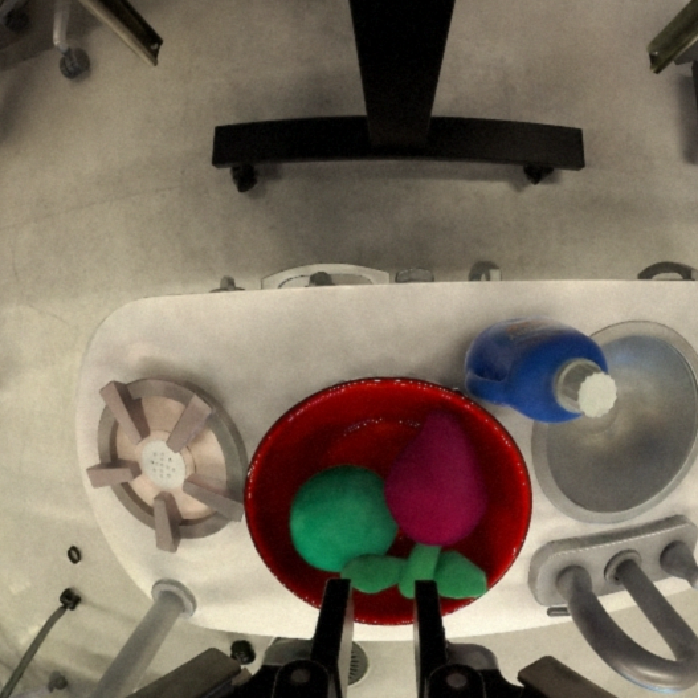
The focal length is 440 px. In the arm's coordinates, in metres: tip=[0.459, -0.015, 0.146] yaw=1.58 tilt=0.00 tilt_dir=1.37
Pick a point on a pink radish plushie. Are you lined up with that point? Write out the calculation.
Pink radish plushie: pixel (435, 513)
Where the gripper would land: (388, 443)
Error right in the image ≈ 0.025 m
Error up in the image ≈ -0.017 m
Image right, in the arm's axes = (cos(yaw), sin(yaw)) = (cos(1.58), sin(1.58)) = (-0.009, 1.000)
Image up, in the arm's axes = (-sin(yaw), cos(yaw)) = (-1.000, -0.009)
Move = error right × image right + error up × image up = 0.025 × (-0.009, 1.000) + (-0.017) × (-1.000, -0.009) = (0.017, 0.025) m
Target = tip + move = (0.459, -0.015) + (0.017, 0.025) = (0.476, 0.010) m
Length of the move = √(0.017² + 0.025²) = 0.030 m
Lined up (within 0.02 m)? 0.030 ≥ 0.02, so no
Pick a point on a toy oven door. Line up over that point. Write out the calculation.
Toy oven door: pixel (297, 272)
Where the gripper would land: (388, 443)
Error right in the image ≈ -0.086 m
Error up in the image ≈ 0.114 m
Image right, in the arm's axes = (cos(yaw), sin(yaw)) = (cos(1.58), sin(1.58)) = (-0.009, 1.000)
Image up, in the arm's axes = (-sin(yaw), cos(yaw)) = (-1.000, -0.009)
Move = error right × image right + error up × image up = -0.086 × (-0.009, 1.000) + 0.114 × (-1.000, -0.009) = (-0.113, -0.087) m
Target = tip + move = (0.459, -0.015) + (-0.113, -0.087) = (0.346, -0.102) m
Length of the move = √((-0.113)² + (-0.087)²) = 0.143 m
Lined up before the move (within 0.02 m)? 0.143 ≥ 0.02, so no
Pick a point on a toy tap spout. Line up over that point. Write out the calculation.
Toy tap spout: pixel (596, 632)
Where the gripper would land: (388, 443)
Error right in the image ≈ 0.113 m
Error up in the image ≈ -0.085 m
Image right, in the arm's axes = (cos(yaw), sin(yaw)) = (cos(1.58), sin(1.58)) = (-0.009, 1.000)
Image up, in the arm's axes = (-sin(yaw), cos(yaw)) = (-1.000, -0.009)
Move = error right × image right + error up × image up = 0.113 × (-0.009, 1.000) + (-0.085) × (-1.000, -0.009) = (0.084, 0.114) m
Target = tip + move = (0.459, -0.015) + (0.084, 0.114) = (0.543, 0.099) m
Length of the move = √(0.084² + 0.114²) = 0.142 m
Lined up before the move (within 0.02 m)? 0.142 ≥ 0.02, so no
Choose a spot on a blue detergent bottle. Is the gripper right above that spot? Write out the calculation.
Blue detergent bottle: pixel (533, 363)
Where the gripper would land: (388, 443)
Error right in the image ≈ 0.067 m
Error up in the image ≈ 0.061 m
Image right, in the arm's axes = (cos(yaw), sin(yaw)) = (cos(1.58), sin(1.58)) = (-0.009, 1.000)
Image up, in the arm's axes = (-sin(yaw), cos(yaw)) = (-1.000, -0.009)
Move = error right × image right + error up × image up = 0.067 × (-0.009, 1.000) + 0.061 × (-1.000, -0.009) = (-0.062, 0.066) m
Target = tip + move = (0.459, -0.015) + (-0.062, 0.066) = (0.397, 0.051) m
Length of the move = √((-0.062)² + 0.066²) = 0.091 m
Lined up (within 0.02 m)? 0.091 ≥ 0.02, so no
